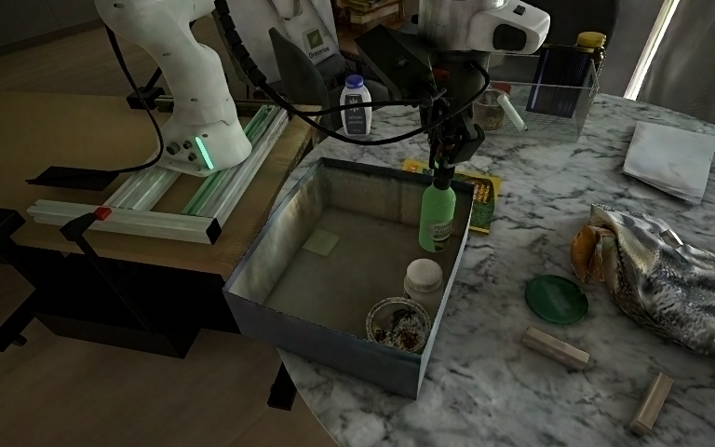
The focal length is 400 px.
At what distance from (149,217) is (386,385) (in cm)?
57.1

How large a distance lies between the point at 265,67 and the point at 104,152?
37.46 inches

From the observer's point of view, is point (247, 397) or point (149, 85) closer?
point (149, 85)

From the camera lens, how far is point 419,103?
35.8 centimetres

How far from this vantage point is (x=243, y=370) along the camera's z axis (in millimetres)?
1346

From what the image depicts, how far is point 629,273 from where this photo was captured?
54.3 cm

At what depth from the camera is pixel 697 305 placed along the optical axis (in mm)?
514

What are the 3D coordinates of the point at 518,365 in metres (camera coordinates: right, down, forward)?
(0.213, 0.189, 0.532)

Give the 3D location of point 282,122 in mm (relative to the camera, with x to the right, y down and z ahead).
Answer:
(-198, -267, 1060)

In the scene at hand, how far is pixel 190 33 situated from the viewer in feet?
2.314

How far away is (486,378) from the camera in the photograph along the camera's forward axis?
1.714 feet

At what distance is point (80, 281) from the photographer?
1.344 meters

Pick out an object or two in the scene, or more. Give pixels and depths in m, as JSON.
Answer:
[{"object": "green bottle", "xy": [438, 240], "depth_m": 0.621}, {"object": "wooden block", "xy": [651, 409], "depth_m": 0.460}, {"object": "sticky note", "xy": [314, 244], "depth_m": 0.708}]

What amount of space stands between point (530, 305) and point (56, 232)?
2.995 feet

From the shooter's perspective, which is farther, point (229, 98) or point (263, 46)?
point (263, 46)

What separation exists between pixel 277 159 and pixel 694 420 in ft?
2.818

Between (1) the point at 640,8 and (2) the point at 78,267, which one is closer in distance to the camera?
(2) the point at 78,267

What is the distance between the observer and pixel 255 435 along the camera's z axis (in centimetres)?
119.6
